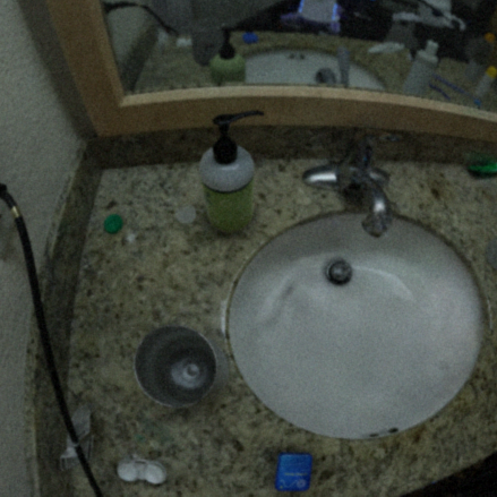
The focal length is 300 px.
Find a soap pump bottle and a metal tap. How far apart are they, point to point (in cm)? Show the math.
Soap pump bottle: at (234, 198), depth ≈ 35.6 cm
Metal tap: at (326, 180), depth ≈ 47.1 cm
Offset across the image ≈ 14.4 cm
Depth offset = 47.1 - 35.6 = 11.5 cm
Total distance = √(offset across the image² + depth offset²) = √(14.4² + 11.5²) = 18.4 cm
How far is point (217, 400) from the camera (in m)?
0.314
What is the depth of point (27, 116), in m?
0.275
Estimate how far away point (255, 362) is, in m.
0.423
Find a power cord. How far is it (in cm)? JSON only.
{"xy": [44, 332], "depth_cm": 19.9}
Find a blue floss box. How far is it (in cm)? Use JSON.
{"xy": [292, 480], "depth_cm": 25.2}
